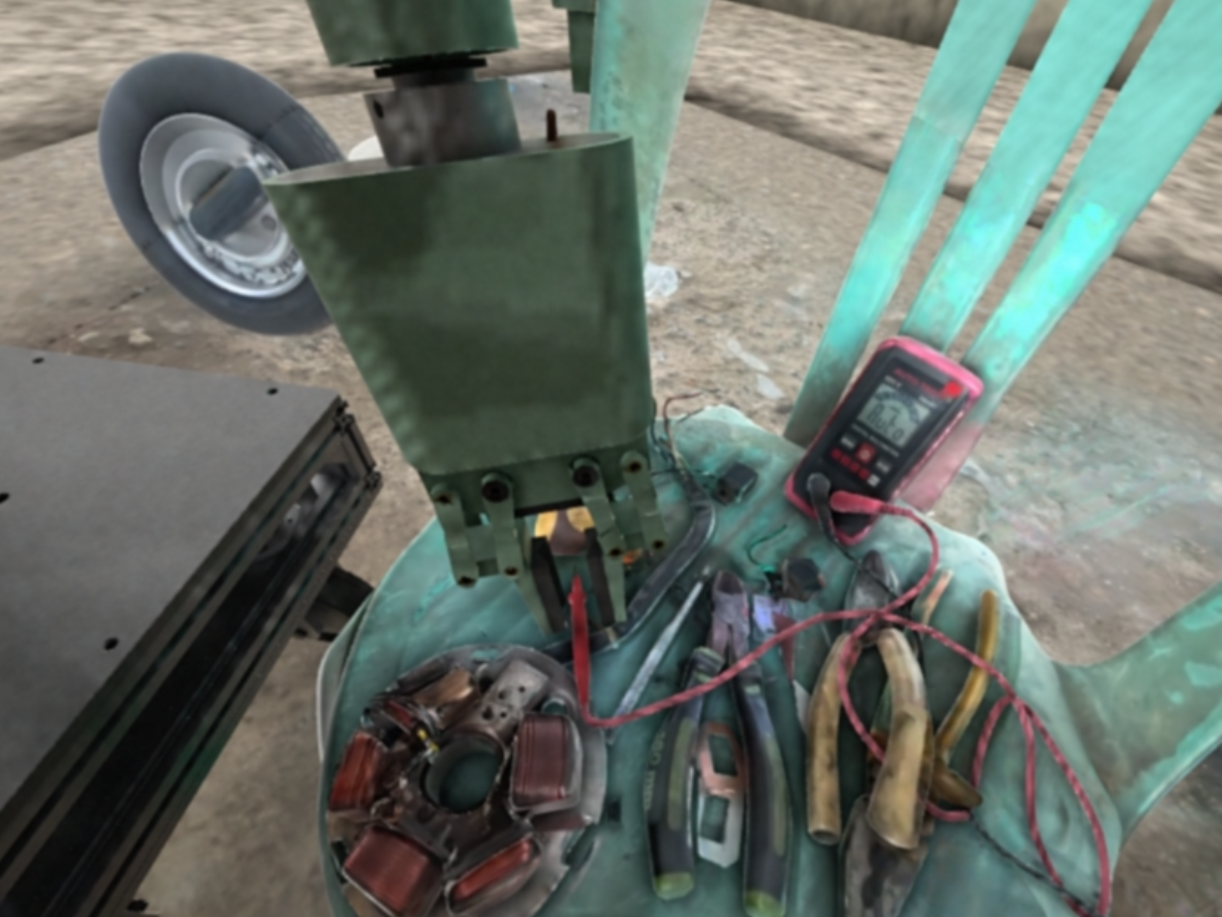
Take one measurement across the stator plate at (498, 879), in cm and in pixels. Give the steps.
Physical span ~ 11.3 cm
Edge pixels: (357, 727), (564, 857)
Span in the image = sqrt((564 - 357)**2 + (857 - 727)**2) = 244 px
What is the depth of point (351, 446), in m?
0.530
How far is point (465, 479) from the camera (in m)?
0.198
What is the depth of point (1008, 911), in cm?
22.5
